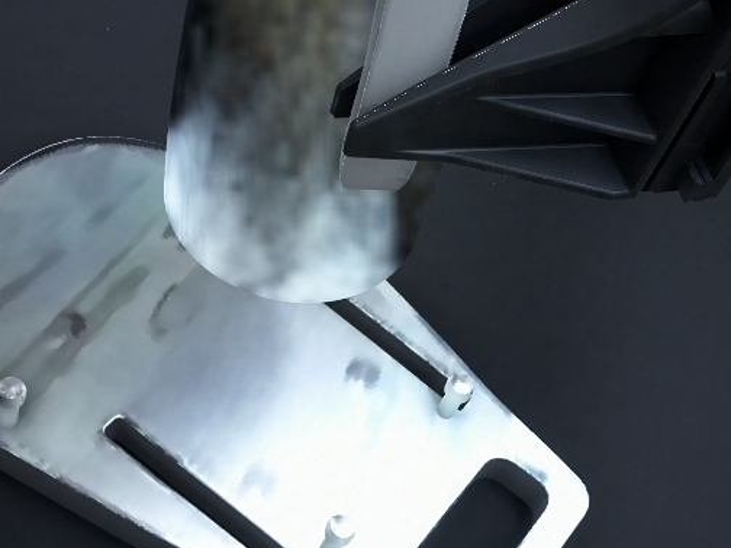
Q: In terms of distance from the camera, by what margin does the spot at pixel (274, 219) exceed the spot at pixel (563, 2) in mm? Reply in plain English.
A: Just about 92 millimeters.
Q: When you look at this photo, can you tell me which of the two, the spot at pixel (654, 276) or the base plate at (83, 277), is positioned farther away from the camera that took it? Reply in plain English.
A: The spot at pixel (654, 276) is further away.
Q: What's the camera depth reading for the spot at pixel (395, 390) in mm? Reply in plain English.
A: Roughly 575 millimeters.
